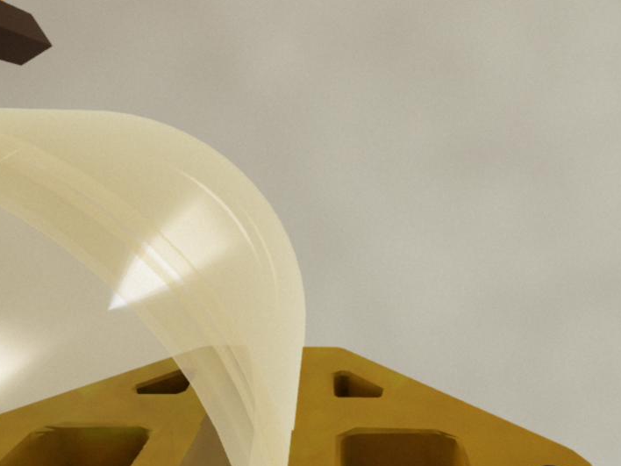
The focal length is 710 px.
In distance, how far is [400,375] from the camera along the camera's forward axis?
7.6 centimetres

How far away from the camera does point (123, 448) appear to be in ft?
0.229

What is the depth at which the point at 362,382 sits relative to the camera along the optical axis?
7.5 cm

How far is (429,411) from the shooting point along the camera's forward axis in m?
0.068

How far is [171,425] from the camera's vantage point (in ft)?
0.222

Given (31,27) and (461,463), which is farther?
(31,27)

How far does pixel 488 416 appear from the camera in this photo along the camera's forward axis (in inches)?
2.62

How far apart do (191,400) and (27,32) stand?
749 mm

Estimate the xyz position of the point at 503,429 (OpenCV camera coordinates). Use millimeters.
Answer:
(18, 18, 64)

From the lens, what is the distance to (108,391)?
0.245 feet

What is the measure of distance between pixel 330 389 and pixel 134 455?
2.0 centimetres

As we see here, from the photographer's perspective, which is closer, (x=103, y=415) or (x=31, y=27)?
(x=103, y=415)

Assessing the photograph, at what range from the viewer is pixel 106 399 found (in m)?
0.073

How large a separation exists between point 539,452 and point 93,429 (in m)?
0.041

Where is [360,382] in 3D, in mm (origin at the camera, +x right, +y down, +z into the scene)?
(5, 16, 76)

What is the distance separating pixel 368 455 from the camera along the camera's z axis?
0.067 metres

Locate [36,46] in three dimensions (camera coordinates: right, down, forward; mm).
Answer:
(-286, -196, 762)

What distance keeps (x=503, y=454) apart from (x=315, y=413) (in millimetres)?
18

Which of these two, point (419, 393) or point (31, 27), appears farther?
point (31, 27)
